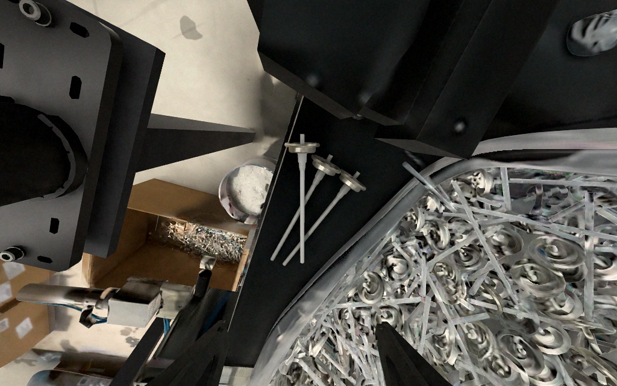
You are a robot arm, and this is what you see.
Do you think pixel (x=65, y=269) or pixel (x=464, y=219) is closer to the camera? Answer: Pixel (x=65, y=269)
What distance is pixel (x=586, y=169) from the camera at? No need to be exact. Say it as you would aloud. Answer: Fourteen centimetres
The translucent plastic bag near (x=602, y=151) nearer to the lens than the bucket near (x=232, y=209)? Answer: Yes
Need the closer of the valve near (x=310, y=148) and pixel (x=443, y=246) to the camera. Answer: The valve near (x=310, y=148)
